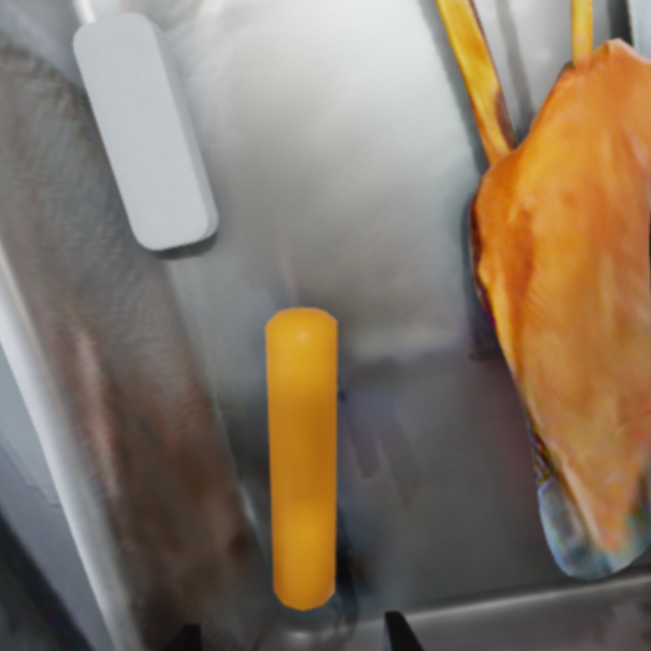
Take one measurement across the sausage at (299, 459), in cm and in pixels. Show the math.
Real size ≈ 2.0 cm
Endpoints: (269, 459), (336, 459)
Size in the image = 336 - 269 = 67 px
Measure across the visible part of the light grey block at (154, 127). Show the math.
Real size ≈ 2.3 cm
Endpoints: (103, 144), (189, 117)
Size in the image = √((189 - 103)² + (144 - 117)²) = 90 px
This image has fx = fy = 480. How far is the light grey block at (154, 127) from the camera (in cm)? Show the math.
Depth = focal length × real size / size in the image = 480 × 2.3 / 90 = 12.3 cm
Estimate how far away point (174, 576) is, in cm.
13.5
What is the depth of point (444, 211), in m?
0.140
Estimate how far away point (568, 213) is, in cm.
11.5
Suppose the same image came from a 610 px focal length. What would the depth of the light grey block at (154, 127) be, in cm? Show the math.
Depth = focal length × real size / size in the image = 610 × 2.3 / 90 = 15.6 cm
